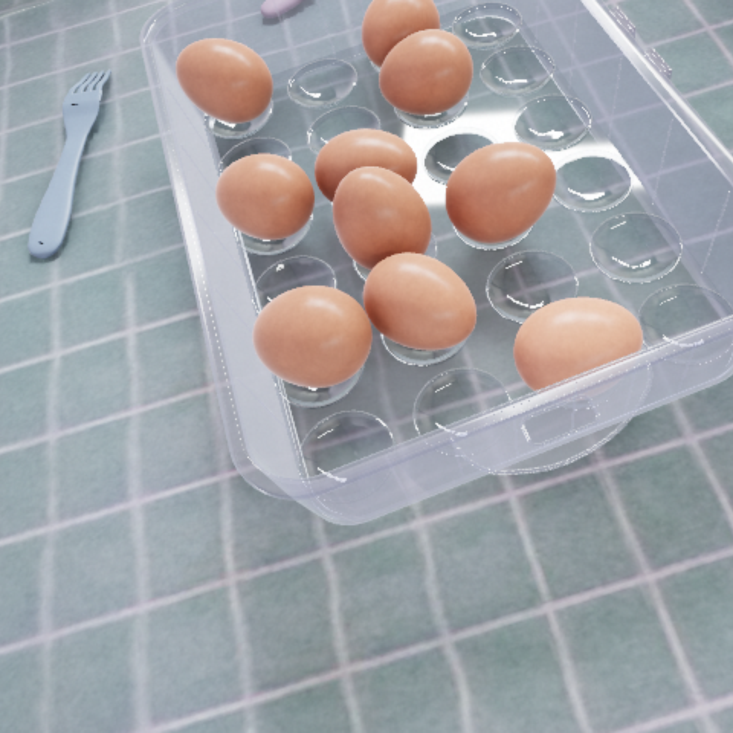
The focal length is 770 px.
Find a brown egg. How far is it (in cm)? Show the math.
Pixel: (321, 344)
Edges: (251, 336), (372, 336)
Size in pixels = 372 - 251 = 121 px
Real size ≈ 5.1 cm
Depth = focal length × real size / size in pixels = 770 × 5.1 / 121 = 32.5 cm
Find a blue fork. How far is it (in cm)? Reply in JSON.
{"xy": [45, 226], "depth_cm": 42.7}
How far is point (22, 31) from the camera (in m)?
0.542
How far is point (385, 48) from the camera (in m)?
0.421
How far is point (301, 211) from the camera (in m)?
0.371
